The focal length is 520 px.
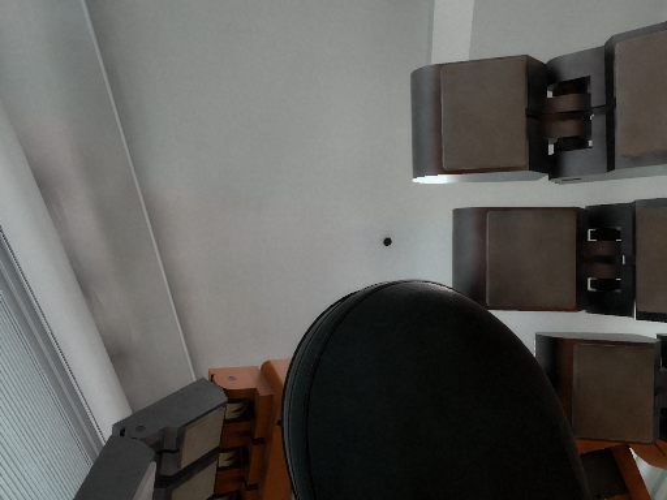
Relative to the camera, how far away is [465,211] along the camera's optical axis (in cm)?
14.6

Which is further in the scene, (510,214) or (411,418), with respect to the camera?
(510,214)

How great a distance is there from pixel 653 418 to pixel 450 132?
9.9 centimetres

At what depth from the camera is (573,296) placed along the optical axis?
0.454 ft

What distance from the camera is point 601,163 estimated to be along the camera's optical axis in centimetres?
12.7

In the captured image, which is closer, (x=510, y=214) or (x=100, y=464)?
(x=510, y=214)

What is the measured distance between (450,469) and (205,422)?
0.705 ft

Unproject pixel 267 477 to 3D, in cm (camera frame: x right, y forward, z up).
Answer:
(-4.1, 32.6, -14.2)

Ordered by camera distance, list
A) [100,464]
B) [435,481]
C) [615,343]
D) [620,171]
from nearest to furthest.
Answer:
[435,481] < [620,171] < [615,343] < [100,464]

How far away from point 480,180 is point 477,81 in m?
0.028

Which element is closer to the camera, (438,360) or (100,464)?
(438,360)

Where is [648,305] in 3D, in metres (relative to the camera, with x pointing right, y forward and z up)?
(0.078, 0.130, -0.014)

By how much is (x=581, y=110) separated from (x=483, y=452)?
87 millimetres

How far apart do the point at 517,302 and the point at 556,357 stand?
2.5 cm

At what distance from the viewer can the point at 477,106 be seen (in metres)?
0.129

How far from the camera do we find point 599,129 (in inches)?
5.02

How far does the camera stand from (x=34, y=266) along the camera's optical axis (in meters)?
1.706

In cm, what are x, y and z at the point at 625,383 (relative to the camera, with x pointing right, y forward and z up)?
(8.1, 14.5, -3.7)

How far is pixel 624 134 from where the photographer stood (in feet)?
0.384

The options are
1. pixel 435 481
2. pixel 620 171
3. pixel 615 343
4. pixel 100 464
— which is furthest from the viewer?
pixel 100 464

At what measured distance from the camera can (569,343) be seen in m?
0.149

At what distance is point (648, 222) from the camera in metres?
0.130
